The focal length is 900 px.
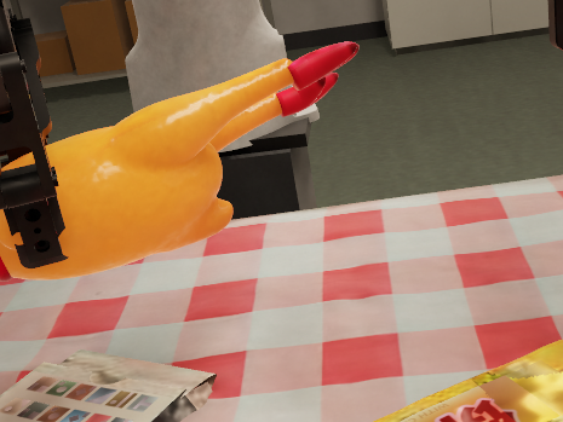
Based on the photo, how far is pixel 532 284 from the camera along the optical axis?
0.498m

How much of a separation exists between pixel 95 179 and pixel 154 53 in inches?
16.23

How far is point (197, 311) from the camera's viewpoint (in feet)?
1.739

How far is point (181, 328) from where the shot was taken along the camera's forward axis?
52.0 centimetres

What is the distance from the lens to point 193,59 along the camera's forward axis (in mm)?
777

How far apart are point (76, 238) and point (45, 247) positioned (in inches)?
0.55

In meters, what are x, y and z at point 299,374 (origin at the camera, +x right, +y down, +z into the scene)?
(0.010, 0.083, 0.456)

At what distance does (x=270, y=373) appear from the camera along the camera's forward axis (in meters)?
0.461

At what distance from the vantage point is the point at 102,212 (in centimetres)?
40.0

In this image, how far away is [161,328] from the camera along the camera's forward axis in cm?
52.3

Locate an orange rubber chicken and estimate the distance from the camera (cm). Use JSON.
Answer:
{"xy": [116, 175], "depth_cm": 40.2}

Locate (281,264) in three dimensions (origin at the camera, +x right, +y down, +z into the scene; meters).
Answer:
(0.000, 0.034, 0.571)

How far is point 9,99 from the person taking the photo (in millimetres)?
348
